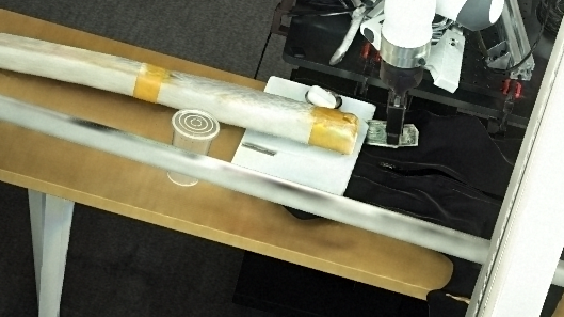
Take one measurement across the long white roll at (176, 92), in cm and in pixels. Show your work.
Real size ≈ 6.3 cm
Edge pixels: (173, 107), (182, 72)
Apparent size = √((182 - 173)² + (107 - 72)²) = 36 px
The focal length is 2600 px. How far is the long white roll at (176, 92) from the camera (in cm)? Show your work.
Distance from the camera = focal length · real size / apparent size = 2600 · 6.3 / 36 = 455.0 cm
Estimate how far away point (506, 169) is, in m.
4.62
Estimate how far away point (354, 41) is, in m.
4.81
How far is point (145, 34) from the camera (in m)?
6.00
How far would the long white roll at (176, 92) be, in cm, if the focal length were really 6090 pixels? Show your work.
Distance from the camera = focal length · real size / apparent size = 6090 · 6.3 / 36 = 1065.8 cm
